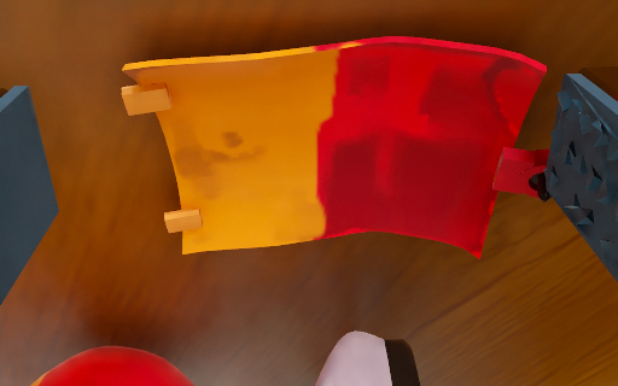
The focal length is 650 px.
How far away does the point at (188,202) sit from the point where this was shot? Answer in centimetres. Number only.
12.3

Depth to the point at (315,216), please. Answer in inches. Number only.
5.0

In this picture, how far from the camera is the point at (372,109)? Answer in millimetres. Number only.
109

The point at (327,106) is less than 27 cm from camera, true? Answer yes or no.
Yes.

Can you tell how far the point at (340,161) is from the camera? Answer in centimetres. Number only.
11.9

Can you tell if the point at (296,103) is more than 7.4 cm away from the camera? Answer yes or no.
Yes.

